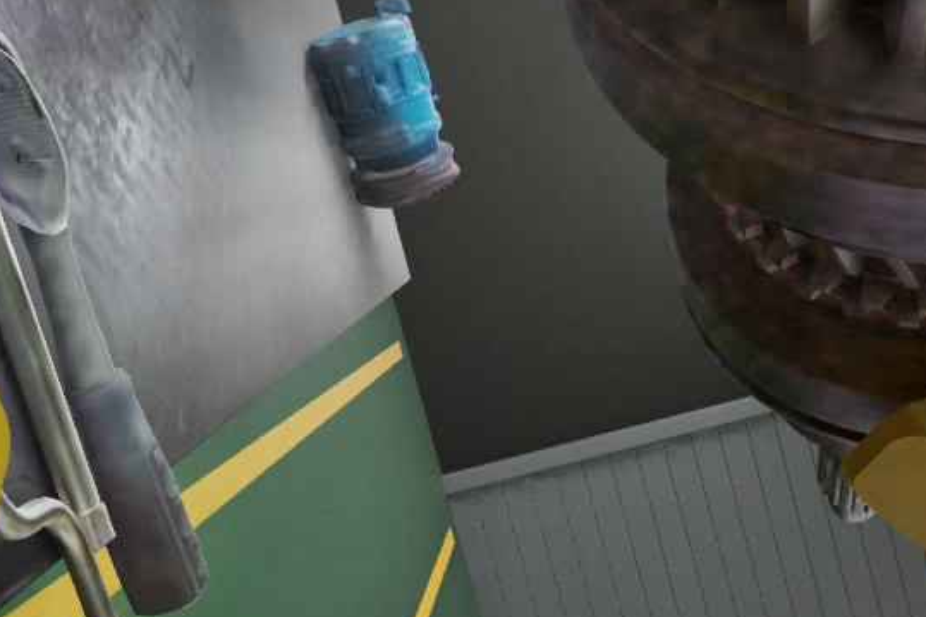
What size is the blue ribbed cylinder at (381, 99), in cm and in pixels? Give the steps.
Physical size: about 21.4 cm
Opposite edges: (356, 20), (414, 203)
Apparent size = sqrt((414 - 356)^2 + (203 - 20)^2) = 192 px
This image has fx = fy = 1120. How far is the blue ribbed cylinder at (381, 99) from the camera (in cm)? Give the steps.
Distance = focal length * physical size / apparent size = 1120 * 21.4 / 192 = 124.8 cm
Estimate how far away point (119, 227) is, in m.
0.59
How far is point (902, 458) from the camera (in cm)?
13.2
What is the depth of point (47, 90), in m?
0.54
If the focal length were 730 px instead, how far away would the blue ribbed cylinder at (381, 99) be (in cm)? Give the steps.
Distance = focal length * physical size / apparent size = 730 * 21.4 / 192 = 81.4 cm
